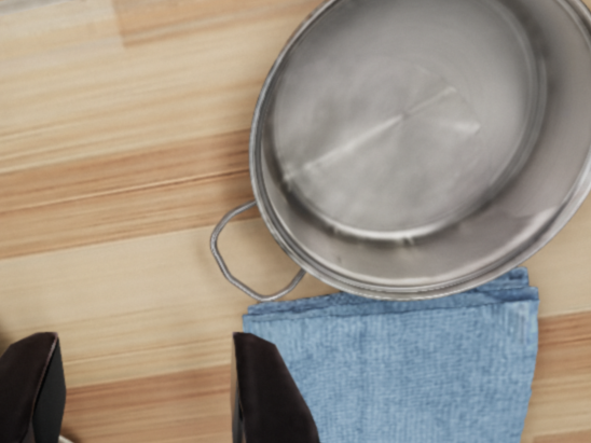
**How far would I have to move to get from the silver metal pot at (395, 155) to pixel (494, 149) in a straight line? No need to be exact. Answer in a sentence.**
I get 3 cm.

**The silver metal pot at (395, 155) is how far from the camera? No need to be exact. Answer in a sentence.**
It's 21 cm away.

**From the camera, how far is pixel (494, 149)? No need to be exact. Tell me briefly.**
Estimated at 22 cm.

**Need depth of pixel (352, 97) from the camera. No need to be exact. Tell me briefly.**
Maybe 20 cm.

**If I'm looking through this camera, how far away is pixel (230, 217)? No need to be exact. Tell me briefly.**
Depth: 20 cm.

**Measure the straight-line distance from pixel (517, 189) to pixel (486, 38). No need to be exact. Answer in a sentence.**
My estimate is 5 cm.

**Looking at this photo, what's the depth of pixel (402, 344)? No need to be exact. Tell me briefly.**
Maybe 24 cm.

